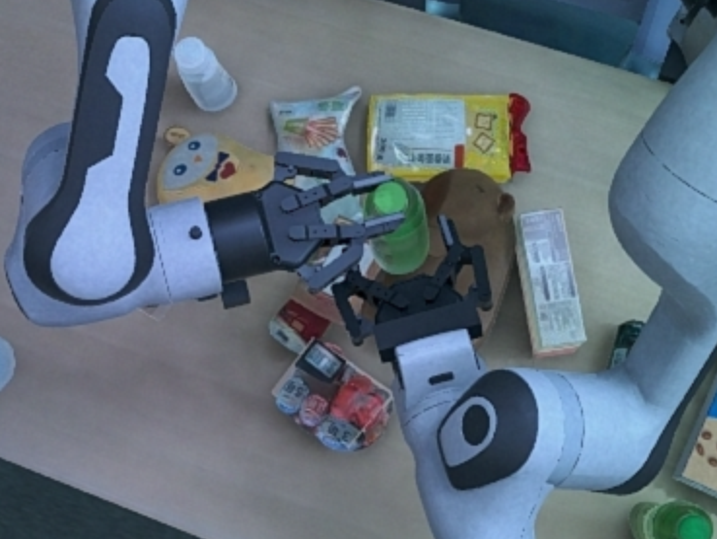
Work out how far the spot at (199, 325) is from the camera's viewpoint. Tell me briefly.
Maybe 4.7ft.
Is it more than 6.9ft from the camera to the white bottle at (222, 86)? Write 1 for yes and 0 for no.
0
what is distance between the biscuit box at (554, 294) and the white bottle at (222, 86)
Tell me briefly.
1.5ft or so.
